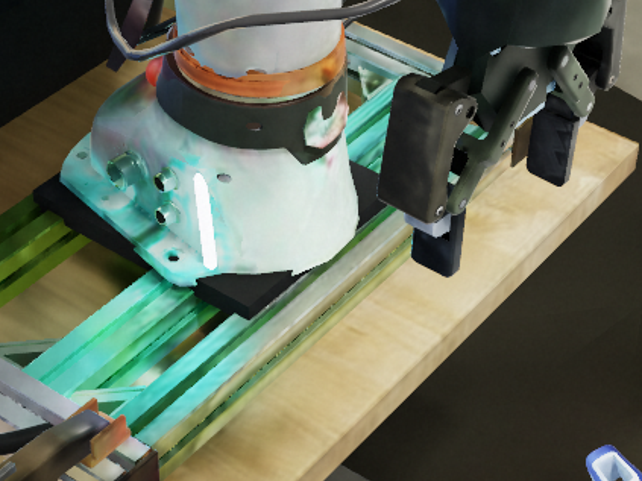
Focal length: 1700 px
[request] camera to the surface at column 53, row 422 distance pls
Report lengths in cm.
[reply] 111.1 cm
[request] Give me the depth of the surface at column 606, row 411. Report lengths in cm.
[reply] 214.4 cm
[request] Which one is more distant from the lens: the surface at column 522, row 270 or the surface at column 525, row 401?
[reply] the surface at column 525, row 401
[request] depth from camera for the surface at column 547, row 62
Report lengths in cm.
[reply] 72.6 cm
